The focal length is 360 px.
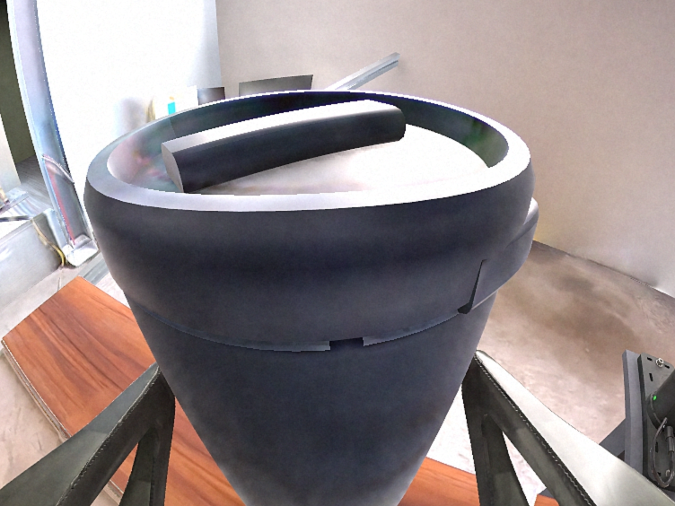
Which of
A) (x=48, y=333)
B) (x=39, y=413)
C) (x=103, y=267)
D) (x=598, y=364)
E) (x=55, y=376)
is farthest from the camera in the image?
(x=598, y=364)

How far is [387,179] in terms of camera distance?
0.206ft

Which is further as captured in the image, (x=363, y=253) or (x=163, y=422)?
(x=163, y=422)

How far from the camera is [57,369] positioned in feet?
1.09

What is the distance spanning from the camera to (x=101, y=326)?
1.300ft

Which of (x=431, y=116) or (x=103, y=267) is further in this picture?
(x=103, y=267)

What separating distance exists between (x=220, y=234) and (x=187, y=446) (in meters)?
0.32

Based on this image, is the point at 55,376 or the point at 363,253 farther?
the point at 55,376

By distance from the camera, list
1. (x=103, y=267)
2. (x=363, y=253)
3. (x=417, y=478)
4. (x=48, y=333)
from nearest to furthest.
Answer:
(x=363, y=253) < (x=417, y=478) < (x=48, y=333) < (x=103, y=267)

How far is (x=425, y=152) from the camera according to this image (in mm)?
77

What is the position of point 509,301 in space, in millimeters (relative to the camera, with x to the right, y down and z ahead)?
(949, 254, 1806)

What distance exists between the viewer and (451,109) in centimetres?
9.0

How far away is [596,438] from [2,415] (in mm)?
1794

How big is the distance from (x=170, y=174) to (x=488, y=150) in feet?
0.22

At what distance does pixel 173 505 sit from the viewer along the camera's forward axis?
22.5cm

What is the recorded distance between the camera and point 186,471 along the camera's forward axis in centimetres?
25.4

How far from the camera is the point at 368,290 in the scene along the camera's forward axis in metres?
0.04

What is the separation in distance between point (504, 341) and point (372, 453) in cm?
172.7

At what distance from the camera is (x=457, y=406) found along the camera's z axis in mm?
1262

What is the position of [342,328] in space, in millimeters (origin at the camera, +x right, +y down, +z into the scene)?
(1, 9, 43)

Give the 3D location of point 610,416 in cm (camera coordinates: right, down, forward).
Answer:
(123.0, 68.9, 114.7)

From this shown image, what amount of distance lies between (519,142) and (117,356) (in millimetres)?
442

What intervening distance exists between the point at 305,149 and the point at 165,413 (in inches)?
3.25
